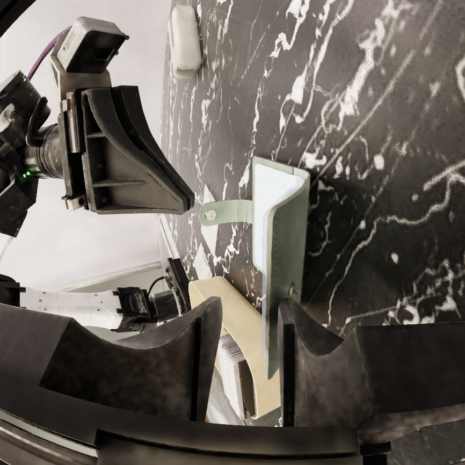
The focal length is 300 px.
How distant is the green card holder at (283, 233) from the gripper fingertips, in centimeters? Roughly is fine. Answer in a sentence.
The Euclidean distance from the gripper fingertips to the green card holder at (283, 233) is 3 cm.
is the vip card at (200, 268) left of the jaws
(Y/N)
Y
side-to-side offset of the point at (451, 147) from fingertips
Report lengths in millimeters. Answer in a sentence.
Measured left/right from the fingertips, the point at (451, 147) sits 82 mm right.
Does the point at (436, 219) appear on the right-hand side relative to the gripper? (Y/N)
Y
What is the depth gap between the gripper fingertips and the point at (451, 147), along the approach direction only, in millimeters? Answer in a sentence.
Counting only the direction the gripper points, the point at (451, 147) is ahead of the jaw tips by 18 mm.
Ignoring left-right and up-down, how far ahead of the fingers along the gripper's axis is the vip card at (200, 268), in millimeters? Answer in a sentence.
The gripper's remaining advance to be level with the vip card at (200, 268) is 225 mm.
